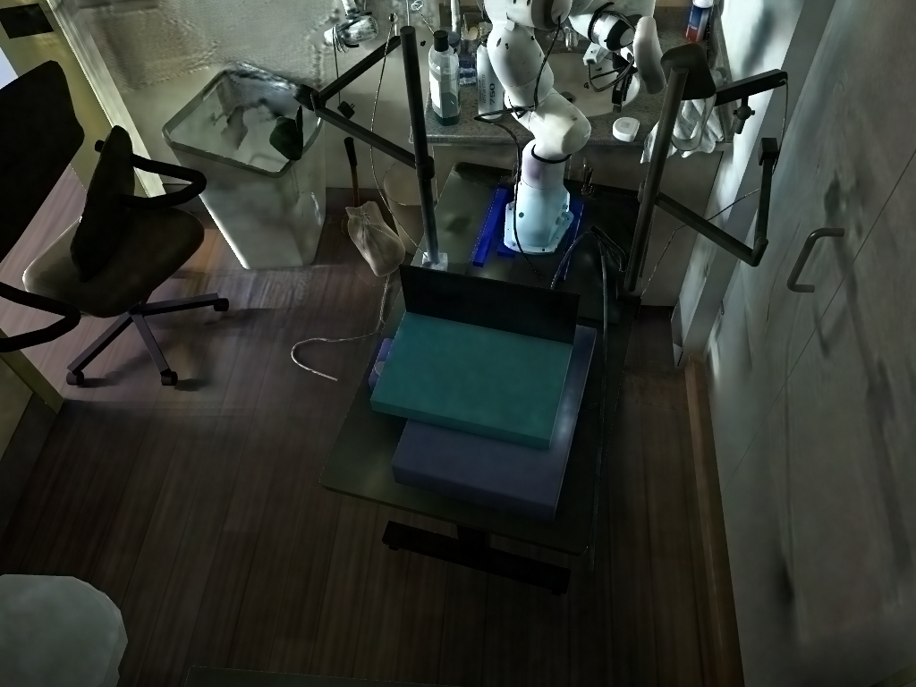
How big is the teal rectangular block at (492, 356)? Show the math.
Actual span ≈ 40.4 cm
Endpoints: (394, 336), (567, 372)
Span in the image = √((567 - 394)² + (372 - 336)²) = 177 px
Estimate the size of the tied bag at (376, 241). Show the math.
Actual span ≈ 29.8 cm
Endpoints: (355, 207), (395, 270)
Span in the image = √((395 - 355)² + (270 - 207)²) = 75 px
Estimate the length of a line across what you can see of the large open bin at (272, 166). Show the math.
Actual span ≈ 73.3 cm
Endpoints: (215, 75), (318, 240)
Span in the image = √((318 - 215)² + (240 - 75)²) = 195 px
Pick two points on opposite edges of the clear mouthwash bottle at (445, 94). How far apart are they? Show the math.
Actual span ≈ 21.6 cm
Endpoints: (443, 51), (447, 126)
Span in the image = √((447 - 443)² + (126 - 51)²) = 75 px
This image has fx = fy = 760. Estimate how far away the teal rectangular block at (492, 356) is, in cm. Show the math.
Distance from the camera = focal length · actual span / span in the image = 760 · 40.4 / 177 = 173.5 cm
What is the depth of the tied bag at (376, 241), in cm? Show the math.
Distance from the camera = focal length · actual span / span in the image = 760 · 29.8 / 75 = 302.0 cm
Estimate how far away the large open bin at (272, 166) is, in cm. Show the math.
Distance from the camera = focal length · actual span / span in the image = 760 · 73.3 / 195 = 285.7 cm
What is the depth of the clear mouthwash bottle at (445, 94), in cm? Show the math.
Distance from the camera = focal length · actual span / span in the image = 760 · 21.6 / 75 = 218.9 cm
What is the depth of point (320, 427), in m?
2.686
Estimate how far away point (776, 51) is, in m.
1.782
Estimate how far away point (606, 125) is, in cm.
220.0
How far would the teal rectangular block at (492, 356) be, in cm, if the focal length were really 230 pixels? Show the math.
Distance from the camera = focal length · actual span / span in the image = 230 · 40.4 / 177 = 52.5 cm
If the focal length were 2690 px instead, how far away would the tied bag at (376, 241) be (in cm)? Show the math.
Distance from the camera = focal length · actual span / span in the image = 2690 · 29.8 / 75 = 1068.8 cm
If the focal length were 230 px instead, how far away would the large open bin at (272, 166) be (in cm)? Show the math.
Distance from the camera = focal length · actual span / span in the image = 230 · 73.3 / 195 = 86.5 cm
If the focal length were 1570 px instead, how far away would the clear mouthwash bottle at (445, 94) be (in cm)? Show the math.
Distance from the camera = focal length · actual span / span in the image = 1570 · 21.6 / 75 = 452.2 cm
